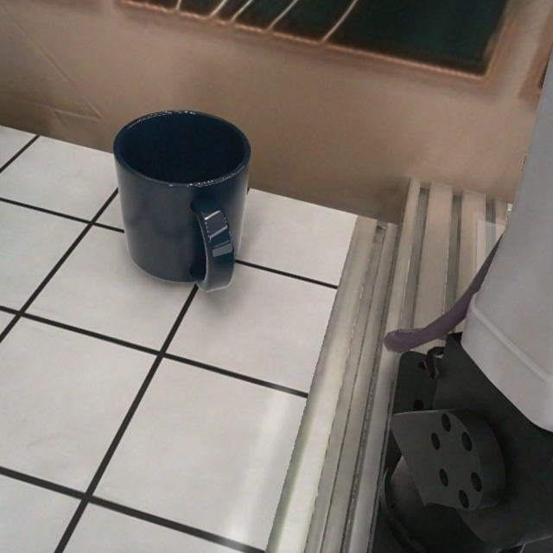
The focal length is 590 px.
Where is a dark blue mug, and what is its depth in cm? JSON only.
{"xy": [168, 222], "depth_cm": 37.5}
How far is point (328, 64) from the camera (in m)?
0.501
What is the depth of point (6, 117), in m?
0.630
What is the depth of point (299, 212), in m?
0.498
